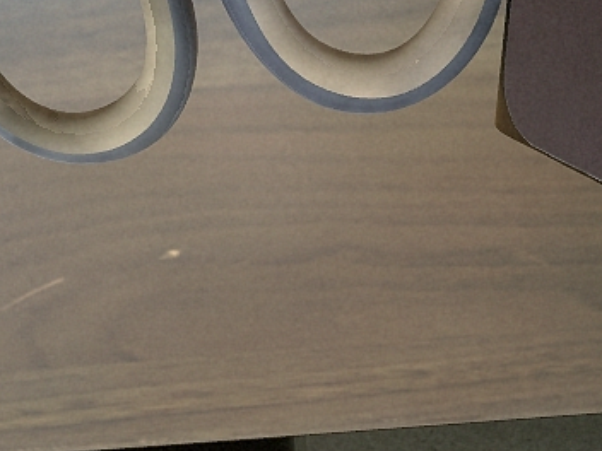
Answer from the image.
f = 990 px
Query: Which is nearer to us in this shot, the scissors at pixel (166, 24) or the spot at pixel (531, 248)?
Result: the scissors at pixel (166, 24)
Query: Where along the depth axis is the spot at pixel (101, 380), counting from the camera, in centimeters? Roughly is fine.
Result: 27cm
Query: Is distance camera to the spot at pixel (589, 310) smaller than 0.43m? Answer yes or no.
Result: yes
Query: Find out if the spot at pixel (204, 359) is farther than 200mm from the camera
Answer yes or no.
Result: yes
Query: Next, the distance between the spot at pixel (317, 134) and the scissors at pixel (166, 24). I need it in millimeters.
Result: 102mm
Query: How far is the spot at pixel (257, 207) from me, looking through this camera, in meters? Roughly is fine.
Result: 0.25m
